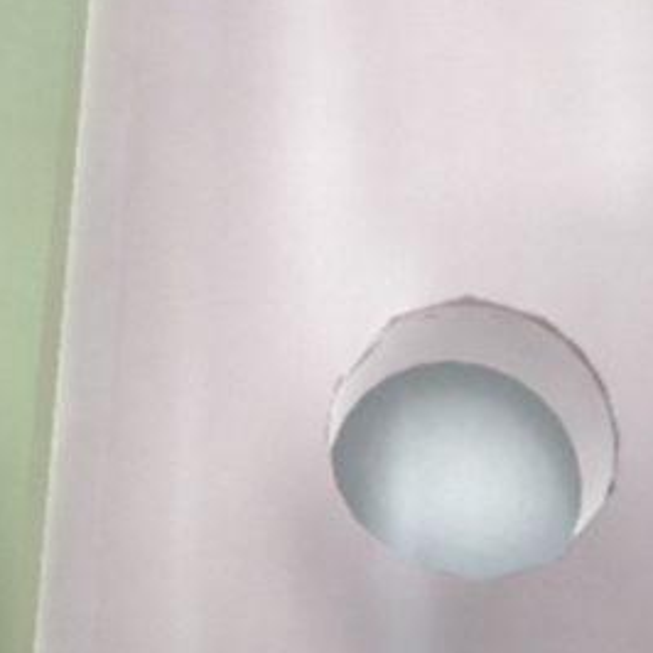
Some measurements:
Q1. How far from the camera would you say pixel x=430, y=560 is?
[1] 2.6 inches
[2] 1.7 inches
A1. 1

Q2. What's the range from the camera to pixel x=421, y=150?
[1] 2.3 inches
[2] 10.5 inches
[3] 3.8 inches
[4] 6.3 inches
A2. 1

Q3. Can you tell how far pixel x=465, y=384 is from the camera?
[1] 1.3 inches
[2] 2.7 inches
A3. 2

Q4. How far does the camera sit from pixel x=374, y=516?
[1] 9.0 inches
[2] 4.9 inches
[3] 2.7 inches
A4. 3

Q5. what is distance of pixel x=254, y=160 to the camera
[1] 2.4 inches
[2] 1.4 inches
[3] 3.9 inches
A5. 1

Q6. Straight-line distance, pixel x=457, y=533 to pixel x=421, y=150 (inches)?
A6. 0.8 inches

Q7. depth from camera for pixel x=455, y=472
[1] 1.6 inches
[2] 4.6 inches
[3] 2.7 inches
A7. 3

